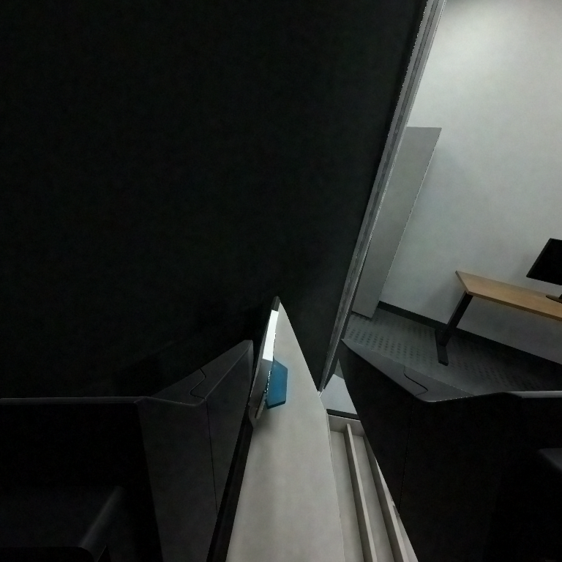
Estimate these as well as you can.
Q: in the gripper's frame, how should the end effector translate to align with the spot at (176, 304)?
A. 9 cm to the left and 0 cm up B. 9 cm to the right and 0 cm up
A.
hand lined up w/ the spot at (143, 353) to within 5 cm?
A. No B. Yes
A.
What's the distance from my viewpoint to the spot at (176, 304)?
A. 5 cm B. 11 cm C. 17 cm D. 8 cm
C.
Is the spot at (244, 228) rightward of where the gripper currently is?
A. No B. Yes
A.
From the fingertips, how far forward (along the gripper axis) is the spot at (143, 353)?
A. 2 cm B. 5 cm
B.
By how much should the gripper move forward to bring its tips level with the spot at (244, 228)?
A. 24 cm B. 12 cm
B.
